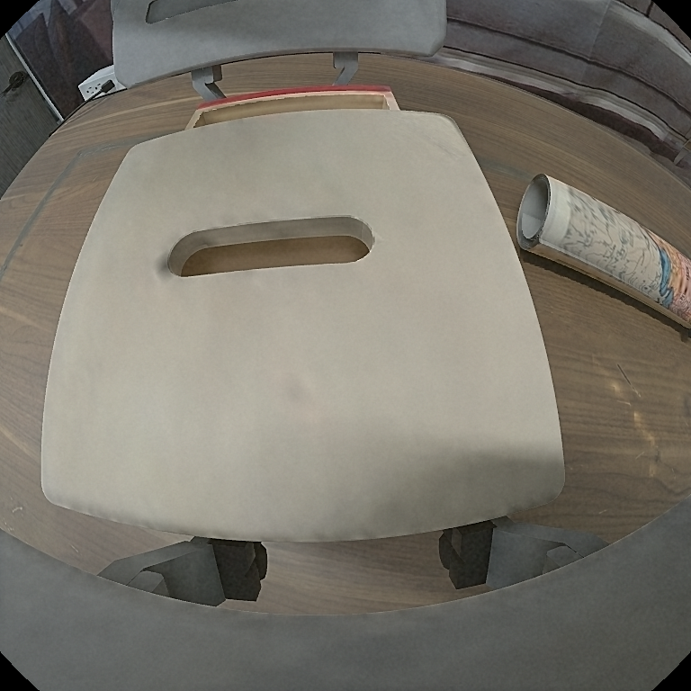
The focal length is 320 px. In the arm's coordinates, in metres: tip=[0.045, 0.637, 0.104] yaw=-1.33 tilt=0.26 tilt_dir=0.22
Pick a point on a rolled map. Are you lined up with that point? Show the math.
Rolled map: at (666, 273)
Where the gripper would land: (347, 498)
Error right in the picture ≈ 0.266 m
Error up in the picture ≈ 0.120 m
Picture right, in the arm's axes = (cos(yaw), sin(yaw)) = (cos(-1.33), sin(-1.33)) = (0.238, -0.971)
Picture up, in the arm's axes = (-sin(yaw), cos(yaw)) = (0.971, 0.238)
Move = error right × picture right + error up × picture up = 0.266 × (0.238, -0.971) + 0.120 × (0.971, 0.238) = (0.180, -0.230) m
Goal = tip + move = (0.045, 0.637) + (0.180, -0.230) = (0.225, 0.407) m
Length of the move = √(0.180² + (-0.230)²) = 0.292 m
Lined up (within 0.02 m)? 0.292 ≥ 0.02, so no
